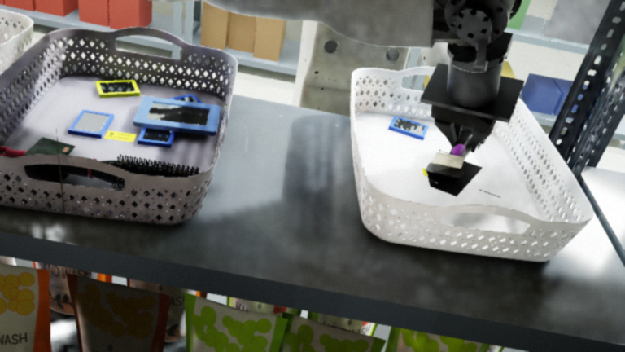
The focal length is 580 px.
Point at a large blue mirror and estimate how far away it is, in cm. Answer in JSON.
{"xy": [189, 120], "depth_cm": 76.0}
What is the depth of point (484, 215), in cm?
71.4
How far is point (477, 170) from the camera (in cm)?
70.3
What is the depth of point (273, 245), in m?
0.607
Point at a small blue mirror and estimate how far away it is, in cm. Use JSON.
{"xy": [145, 137], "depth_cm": 72.1}
